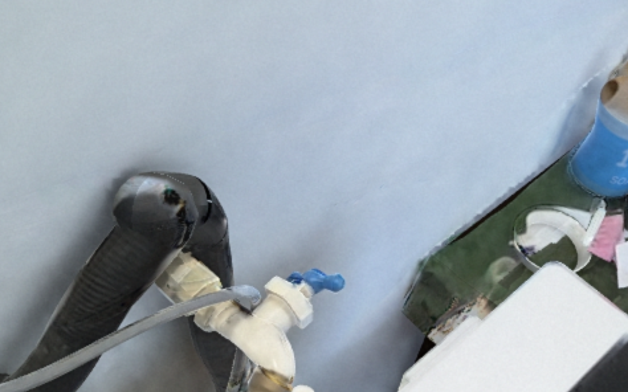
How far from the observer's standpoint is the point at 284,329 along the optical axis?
2.698 feet

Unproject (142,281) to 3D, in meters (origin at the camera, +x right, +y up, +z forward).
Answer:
(-0.111, -0.056, 0.818)

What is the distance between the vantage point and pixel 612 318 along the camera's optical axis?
101.3cm

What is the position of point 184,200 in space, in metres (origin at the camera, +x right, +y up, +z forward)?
(-0.083, -0.003, 0.811)

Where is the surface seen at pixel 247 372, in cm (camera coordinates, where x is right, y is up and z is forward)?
(-5.9, -15.7, 109.6)

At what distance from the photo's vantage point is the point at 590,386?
3.166ft

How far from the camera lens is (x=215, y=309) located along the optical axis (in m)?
0.828

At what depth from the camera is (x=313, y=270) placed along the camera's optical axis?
0.835m

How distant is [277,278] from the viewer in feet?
2.731

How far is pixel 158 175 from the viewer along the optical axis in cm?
81.6

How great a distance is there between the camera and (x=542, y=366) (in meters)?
0.971

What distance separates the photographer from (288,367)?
0.797 metres
